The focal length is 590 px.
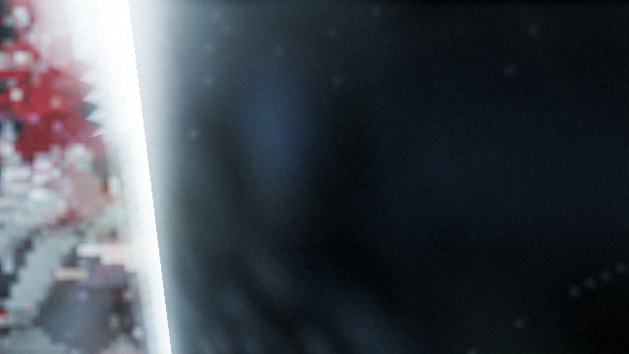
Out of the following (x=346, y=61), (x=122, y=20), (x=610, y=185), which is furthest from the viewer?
(x=122, y=20)

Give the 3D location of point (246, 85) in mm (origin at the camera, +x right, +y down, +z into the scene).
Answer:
(-107, -144, 922)

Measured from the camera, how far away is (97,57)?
1146mm

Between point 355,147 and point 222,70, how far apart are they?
0.307 metres

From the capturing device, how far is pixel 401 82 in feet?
2.218

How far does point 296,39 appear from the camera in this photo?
31.25 inches

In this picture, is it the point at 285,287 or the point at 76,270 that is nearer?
the point at 285,287

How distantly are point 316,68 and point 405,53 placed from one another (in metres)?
0.157

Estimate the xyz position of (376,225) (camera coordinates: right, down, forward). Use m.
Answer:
(0.084, 0.065, 0.793)

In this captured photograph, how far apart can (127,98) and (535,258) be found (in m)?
0.905

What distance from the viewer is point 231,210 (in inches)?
43.23

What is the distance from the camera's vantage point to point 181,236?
1.322m

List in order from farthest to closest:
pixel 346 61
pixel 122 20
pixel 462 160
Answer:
pixel 122 20
pixel 346 61
pixel 462 160

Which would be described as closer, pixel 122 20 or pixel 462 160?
pixel 462 160

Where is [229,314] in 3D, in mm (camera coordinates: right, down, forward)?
(-182, 293, 1260)

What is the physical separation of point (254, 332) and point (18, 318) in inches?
20.57

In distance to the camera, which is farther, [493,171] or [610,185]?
[493,171]

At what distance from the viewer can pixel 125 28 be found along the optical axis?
1.158 metres

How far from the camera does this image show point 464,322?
726mm

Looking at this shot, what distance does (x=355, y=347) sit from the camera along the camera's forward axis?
3.053 feet

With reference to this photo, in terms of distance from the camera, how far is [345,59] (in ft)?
2.408

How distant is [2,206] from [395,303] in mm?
797

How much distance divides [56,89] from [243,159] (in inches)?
16.08
